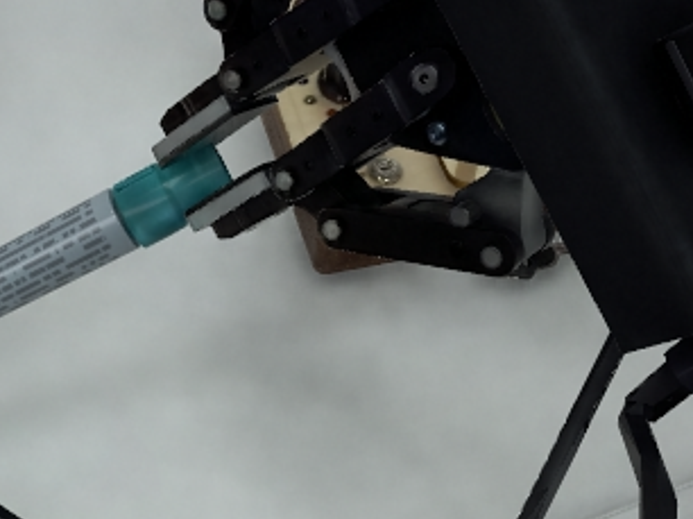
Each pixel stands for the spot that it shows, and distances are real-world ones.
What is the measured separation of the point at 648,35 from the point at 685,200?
0.084 feet

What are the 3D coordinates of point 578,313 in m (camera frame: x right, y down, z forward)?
(0.094, 0.022, 0.471)

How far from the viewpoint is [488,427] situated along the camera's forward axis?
1.426 feet

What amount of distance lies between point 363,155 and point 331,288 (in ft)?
0.571

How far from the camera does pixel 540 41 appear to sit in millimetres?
169

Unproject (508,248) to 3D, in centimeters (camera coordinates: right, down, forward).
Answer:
(3.9, -0.3, 28.3)

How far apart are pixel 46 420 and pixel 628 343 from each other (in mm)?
289

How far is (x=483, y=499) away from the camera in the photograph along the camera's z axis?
1.364ft

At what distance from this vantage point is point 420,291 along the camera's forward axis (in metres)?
0.471

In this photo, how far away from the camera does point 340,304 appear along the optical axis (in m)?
0.464

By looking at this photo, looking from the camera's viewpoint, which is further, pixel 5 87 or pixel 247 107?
pixel 5 87

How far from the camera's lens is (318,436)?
16.78 inches

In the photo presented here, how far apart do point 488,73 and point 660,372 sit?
5.6cm

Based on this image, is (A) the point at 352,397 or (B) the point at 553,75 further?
(A) the point at 352,397

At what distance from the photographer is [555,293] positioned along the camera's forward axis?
476mm

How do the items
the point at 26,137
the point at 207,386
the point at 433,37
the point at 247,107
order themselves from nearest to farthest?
the point at 433,37 < the point at 247,107 < the point at 207,386 < the point at 26,137

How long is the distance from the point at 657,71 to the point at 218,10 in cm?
16.3

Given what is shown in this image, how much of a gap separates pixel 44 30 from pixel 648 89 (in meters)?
0.431

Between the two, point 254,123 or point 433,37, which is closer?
point 433,37

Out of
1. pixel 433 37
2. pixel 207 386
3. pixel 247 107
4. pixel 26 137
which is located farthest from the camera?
pixel 26 137

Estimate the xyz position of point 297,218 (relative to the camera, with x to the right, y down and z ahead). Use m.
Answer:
(-0.020, -0.017, 0.484)

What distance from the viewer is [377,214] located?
11.88 inches

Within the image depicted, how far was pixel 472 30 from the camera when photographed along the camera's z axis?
0.179 metres
